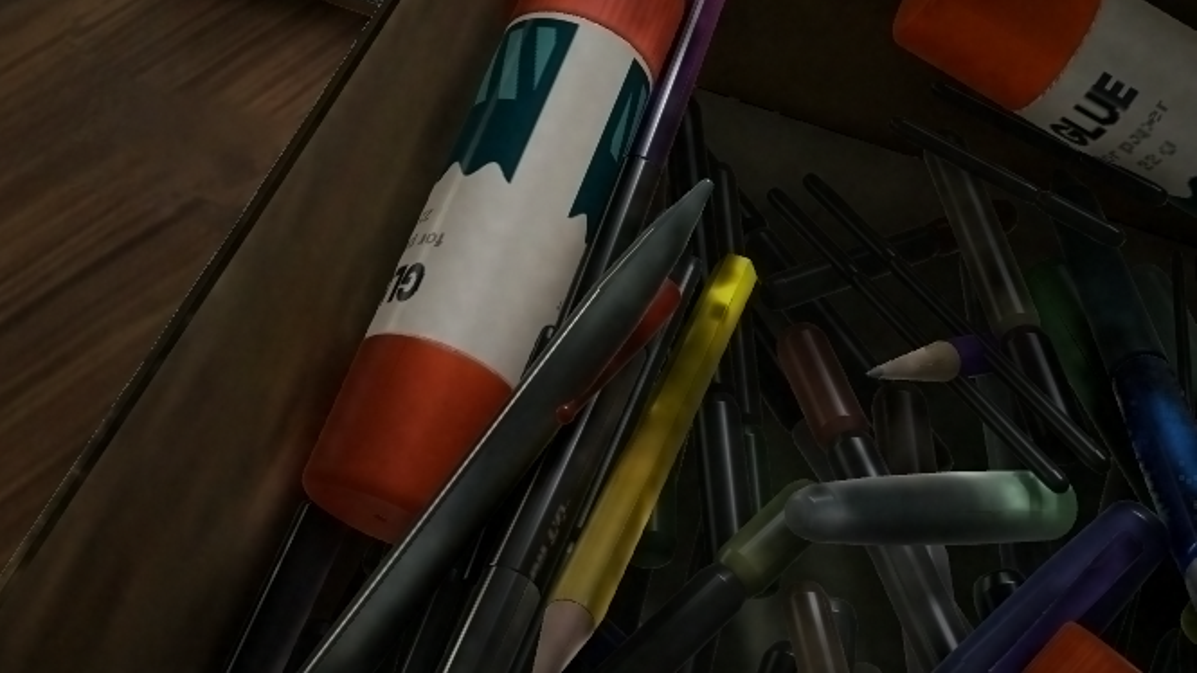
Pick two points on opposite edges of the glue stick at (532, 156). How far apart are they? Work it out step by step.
Physical size ≈ 2.6 cm
Edges: (462, 124), (608, 191)
Apparent size = √((608 − 462)² + (191 − 124)²) = 161 px
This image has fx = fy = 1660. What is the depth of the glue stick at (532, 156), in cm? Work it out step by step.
Distance from the camera = focal length × physical size ÷ apparent size = 1660 × 2.6 ÷ 161 = 26.8 cm
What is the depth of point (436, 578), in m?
0.230
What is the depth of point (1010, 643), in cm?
22.7
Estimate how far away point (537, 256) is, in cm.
25.4
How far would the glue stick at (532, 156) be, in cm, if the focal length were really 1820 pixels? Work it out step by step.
Distance from the camera = focal length × physical size ÷ apparent size = 1820 × 2.6 ÷ 161 = 29.4 cm
